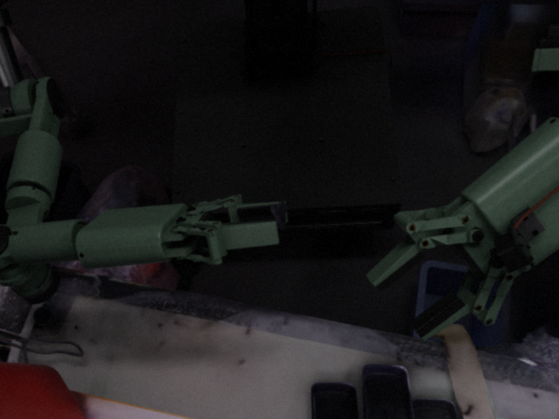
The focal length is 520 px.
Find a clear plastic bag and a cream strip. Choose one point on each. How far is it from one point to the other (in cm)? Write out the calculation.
Clear plastic bag: at (522, 388), depth: about 71.7 cm
Cream strip: at (473, 408), depth: about 70.7 cm
Offset in the image plane: about 7.5 cm
Depth offset = 71.7 - 70.7 = 1.0 cm
Total distance = sqrt(offset in the image plane^2 + depth offset^2) = sqrt(7.5^2 + 1.0^2) = 7.6 cm
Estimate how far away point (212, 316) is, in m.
0.809
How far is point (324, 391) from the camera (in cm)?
74.8
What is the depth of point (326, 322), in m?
0.784
